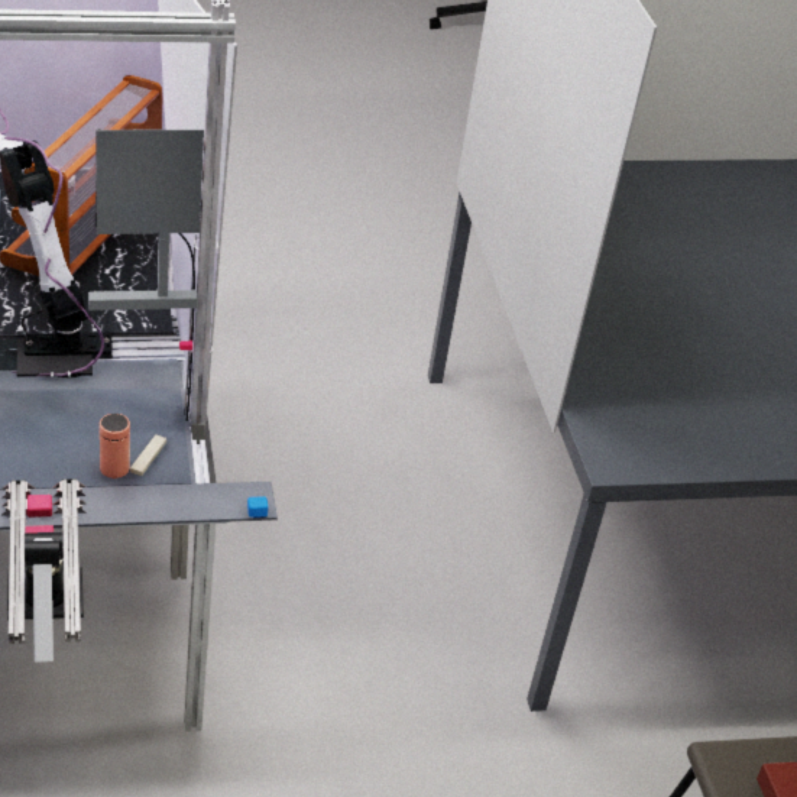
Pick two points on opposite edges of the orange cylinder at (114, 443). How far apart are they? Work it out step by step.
Real size ≈ 14.1 cm
Endpoints: (114, 413), (114, 478)
Size in pixels = 478 - 413 = 65 px
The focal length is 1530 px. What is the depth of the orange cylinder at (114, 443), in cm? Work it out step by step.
Depth = focal length × real size / size in pixels = 1530 × 14.1 / 65 = 331.9 cm
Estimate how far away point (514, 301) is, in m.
3.757
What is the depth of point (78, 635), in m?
2.873
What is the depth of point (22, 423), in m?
3.307
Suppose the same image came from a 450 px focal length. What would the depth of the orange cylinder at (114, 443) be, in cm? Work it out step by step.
Depth = focal length × real size / size in pixels = 450 × 14.1 / 65 = 97.6 cm
